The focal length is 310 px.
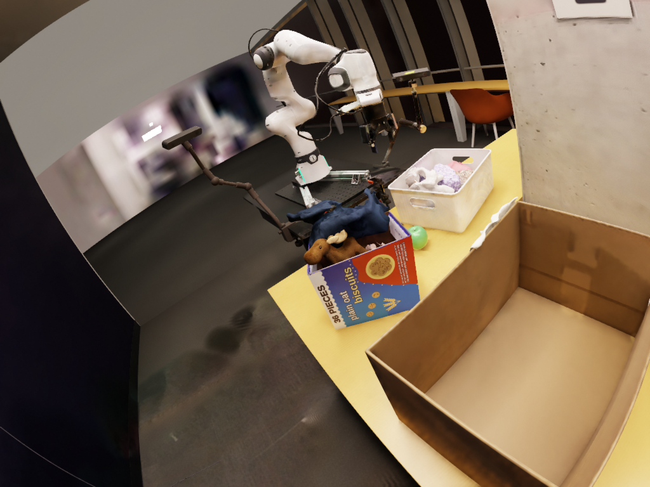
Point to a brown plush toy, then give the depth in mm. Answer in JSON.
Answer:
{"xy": [353, 248], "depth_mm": 787}

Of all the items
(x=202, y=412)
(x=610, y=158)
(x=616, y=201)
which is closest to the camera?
(x=610, y=158)

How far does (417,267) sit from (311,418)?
100.5 centimetres

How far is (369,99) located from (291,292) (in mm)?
690

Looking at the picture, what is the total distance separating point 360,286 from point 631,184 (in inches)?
33.48

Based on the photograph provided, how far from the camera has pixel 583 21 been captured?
1.410 feet

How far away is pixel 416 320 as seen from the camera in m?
0.47

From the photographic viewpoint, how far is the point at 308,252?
0.71 metres

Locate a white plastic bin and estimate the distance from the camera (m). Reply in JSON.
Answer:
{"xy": [444, 217], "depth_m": 0.985}

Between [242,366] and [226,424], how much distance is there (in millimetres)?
432

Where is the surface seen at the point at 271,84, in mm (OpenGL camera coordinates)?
(-235, 701, -1213)

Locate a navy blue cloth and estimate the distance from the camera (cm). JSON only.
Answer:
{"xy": [369, 215], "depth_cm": 77.4}

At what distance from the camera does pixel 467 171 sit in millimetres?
1082

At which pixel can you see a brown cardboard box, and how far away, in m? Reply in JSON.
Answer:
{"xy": [537, 355], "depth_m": 0.527}

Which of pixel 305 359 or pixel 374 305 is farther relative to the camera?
pixel 305 359

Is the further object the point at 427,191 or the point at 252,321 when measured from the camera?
the point at 252,321

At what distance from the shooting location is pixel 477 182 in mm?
998

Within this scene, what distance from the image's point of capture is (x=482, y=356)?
23.40 inches

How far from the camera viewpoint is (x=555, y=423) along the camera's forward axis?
0.39 meters

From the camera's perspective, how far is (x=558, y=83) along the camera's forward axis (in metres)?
0.61

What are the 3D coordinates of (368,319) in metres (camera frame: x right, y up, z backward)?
(0.120, -0.209, -0.825)
